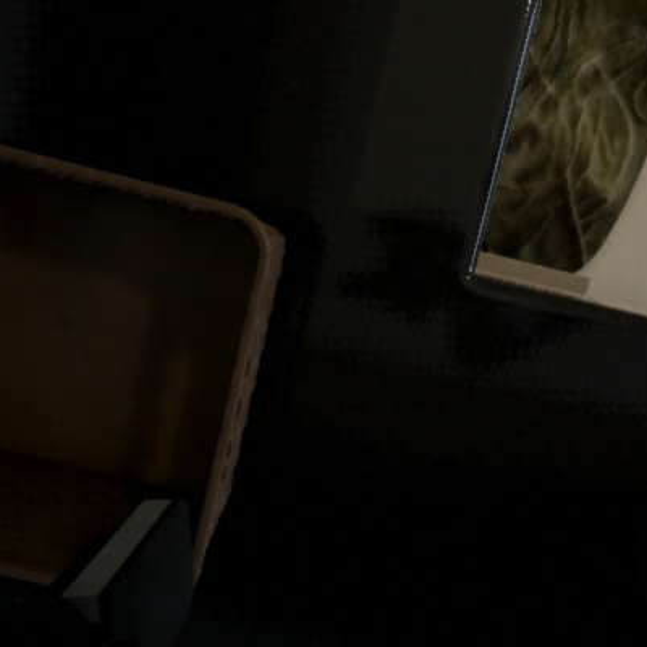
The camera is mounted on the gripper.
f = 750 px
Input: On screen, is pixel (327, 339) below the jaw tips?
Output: no
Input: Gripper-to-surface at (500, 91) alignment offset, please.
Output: 0.050 m to the right, 0.121 m up
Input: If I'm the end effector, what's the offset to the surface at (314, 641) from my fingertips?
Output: 0.057 m to the left, 0.194 m down, 0.270 m forward
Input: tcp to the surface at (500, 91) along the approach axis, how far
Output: about 0.280 m
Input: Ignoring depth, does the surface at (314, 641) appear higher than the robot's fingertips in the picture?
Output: no
